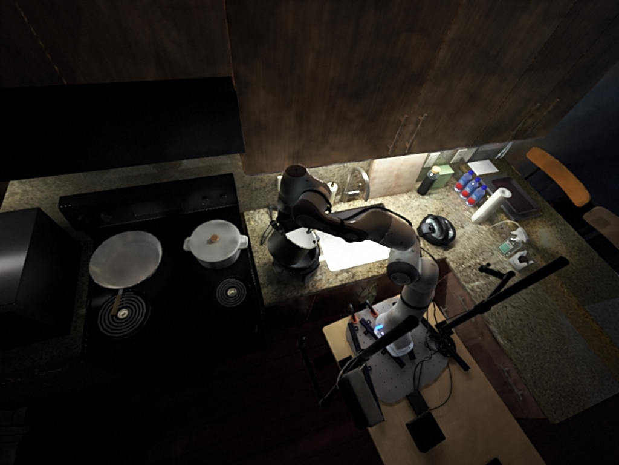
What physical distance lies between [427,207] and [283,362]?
5.011 feet

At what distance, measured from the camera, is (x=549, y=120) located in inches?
53.60

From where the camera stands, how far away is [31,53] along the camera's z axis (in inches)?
23.74

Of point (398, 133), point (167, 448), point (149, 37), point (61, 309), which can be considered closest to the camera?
point (149, 37)

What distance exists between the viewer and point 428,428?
1.25 m

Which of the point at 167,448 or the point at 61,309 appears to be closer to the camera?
the point at 61,309

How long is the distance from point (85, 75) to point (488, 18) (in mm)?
1130

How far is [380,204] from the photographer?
1.89 meters

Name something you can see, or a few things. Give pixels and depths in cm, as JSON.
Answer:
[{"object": "cookware", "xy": [222, 242], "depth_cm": 137.2}, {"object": "pressure cooker lid", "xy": [439, 236], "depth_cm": 170.9}, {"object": "tray", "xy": [518, 199], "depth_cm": 183.7}, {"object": "dark brown panel", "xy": [471, 88], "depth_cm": 105.5}, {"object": "frying pan", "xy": [125, 259], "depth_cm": 139.5}]

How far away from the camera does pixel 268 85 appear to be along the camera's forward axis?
0.82m

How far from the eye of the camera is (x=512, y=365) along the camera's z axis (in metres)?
1.42

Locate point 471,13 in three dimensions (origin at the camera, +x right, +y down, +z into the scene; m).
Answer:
(0.478, -0.645, 0.817)

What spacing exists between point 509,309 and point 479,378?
41.5 centimetres

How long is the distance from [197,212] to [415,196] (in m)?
1.43

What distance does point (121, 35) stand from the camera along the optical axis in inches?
24.53

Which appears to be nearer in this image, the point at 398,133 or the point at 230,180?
the point at 398,133

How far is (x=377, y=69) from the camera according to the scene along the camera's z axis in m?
0.88

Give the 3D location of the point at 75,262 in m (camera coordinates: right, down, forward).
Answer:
(-1.160, 0.148, 1.374)
